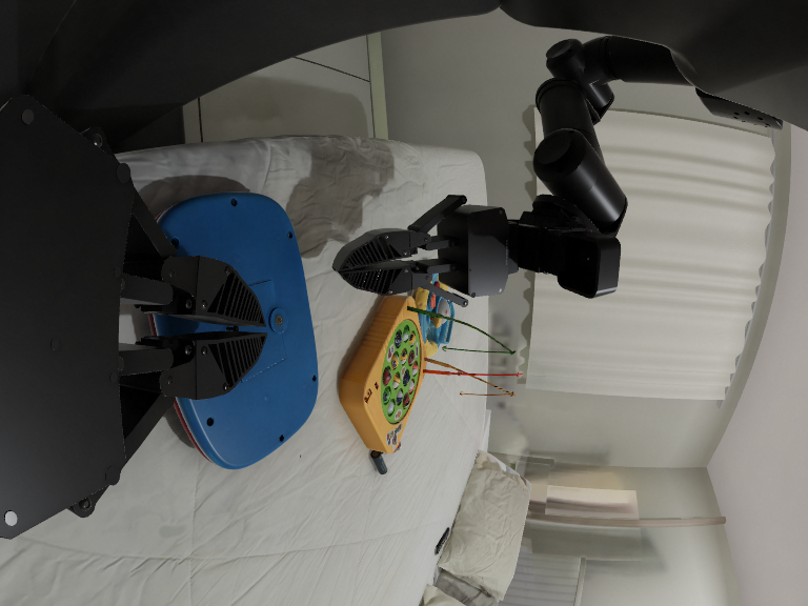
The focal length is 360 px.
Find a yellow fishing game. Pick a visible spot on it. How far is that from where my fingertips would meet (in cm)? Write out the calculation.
Where the fingertips would meet: at (243, 329), depth: about 17.5 cm
Yellow fishing game: at (376, 344), depth: about 39.6 cm
Ahead = object depth - fingertip depth = 39.6 - 17.5 = 22.1 cm
Right of the fingertips: about 5.3 cm
Down from the fingertips: about 3.3 cm
Distance = sqrt(ahead^2 + right^2 + down^2) = sqrt(22.1^2 + 5.3^2 + 3.3^2) = 23.0 cm
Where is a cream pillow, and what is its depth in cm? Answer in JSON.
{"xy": [485, 525], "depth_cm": 111.9}
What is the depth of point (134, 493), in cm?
14.7
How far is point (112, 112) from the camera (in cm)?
24.9
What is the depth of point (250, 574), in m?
0.231
